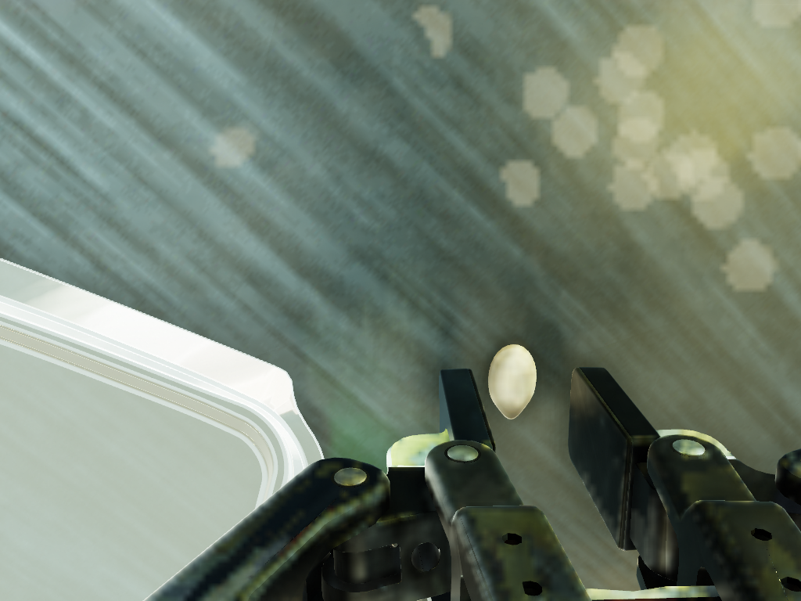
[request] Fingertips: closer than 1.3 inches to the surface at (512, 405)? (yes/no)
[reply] Yes
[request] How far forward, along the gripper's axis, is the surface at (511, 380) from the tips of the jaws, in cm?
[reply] 1.1 centimeters
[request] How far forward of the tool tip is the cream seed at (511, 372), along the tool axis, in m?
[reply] 0.011 meters
